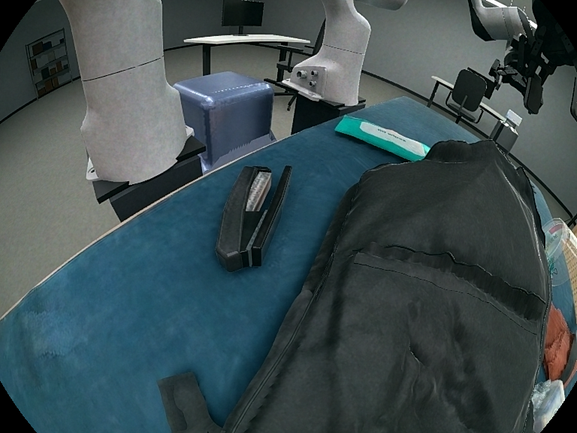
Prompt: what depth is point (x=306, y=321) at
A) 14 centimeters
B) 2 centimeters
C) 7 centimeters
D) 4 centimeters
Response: A) 14 centimeters

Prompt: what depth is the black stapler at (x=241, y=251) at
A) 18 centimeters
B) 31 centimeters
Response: A) 18 centimeters

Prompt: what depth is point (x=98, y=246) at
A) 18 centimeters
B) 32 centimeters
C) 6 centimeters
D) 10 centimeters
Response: A) 18 centimeters

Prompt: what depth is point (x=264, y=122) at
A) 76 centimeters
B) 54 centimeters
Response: B) 54 centimeters

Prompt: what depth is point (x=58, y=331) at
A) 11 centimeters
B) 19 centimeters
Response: A) 11 centimeters

